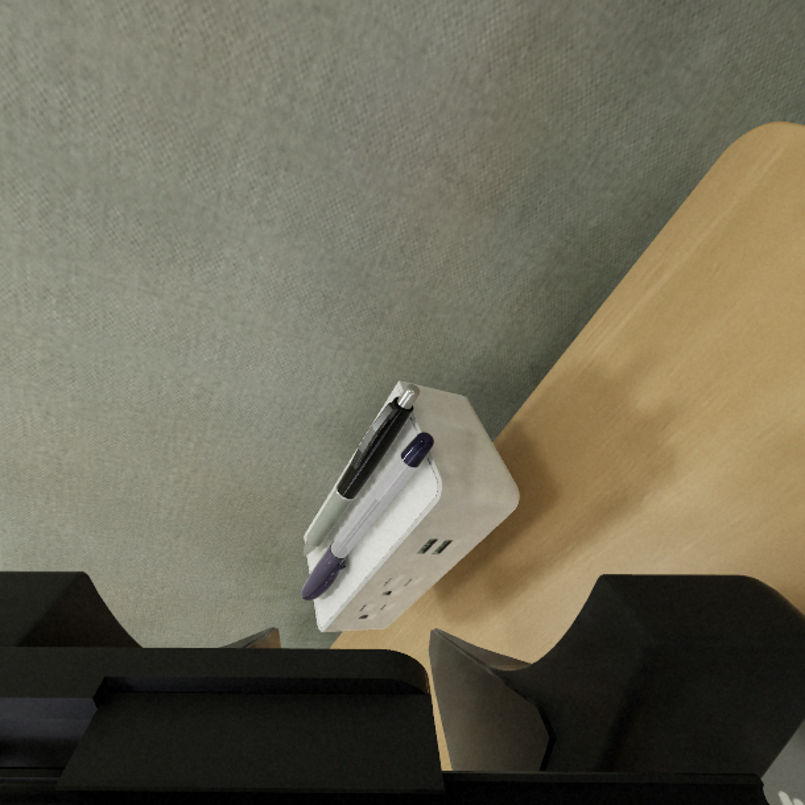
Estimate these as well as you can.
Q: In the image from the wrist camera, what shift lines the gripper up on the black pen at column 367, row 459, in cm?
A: right: 0.5 cm / up: 2.9 cm
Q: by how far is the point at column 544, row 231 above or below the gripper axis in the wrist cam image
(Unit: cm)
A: up: 12.6 cm
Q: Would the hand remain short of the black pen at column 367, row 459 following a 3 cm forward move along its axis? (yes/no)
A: yes
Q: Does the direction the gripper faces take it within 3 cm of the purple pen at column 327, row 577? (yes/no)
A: no
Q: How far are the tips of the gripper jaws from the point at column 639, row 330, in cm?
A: 17.8 cm
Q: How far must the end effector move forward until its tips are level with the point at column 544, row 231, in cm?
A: 20.4 cm
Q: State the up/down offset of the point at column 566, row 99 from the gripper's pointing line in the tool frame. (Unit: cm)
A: up: 18.9 cm
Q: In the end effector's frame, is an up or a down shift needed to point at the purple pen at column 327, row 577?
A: down
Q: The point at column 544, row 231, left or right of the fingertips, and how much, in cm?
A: right: 11.8 cm
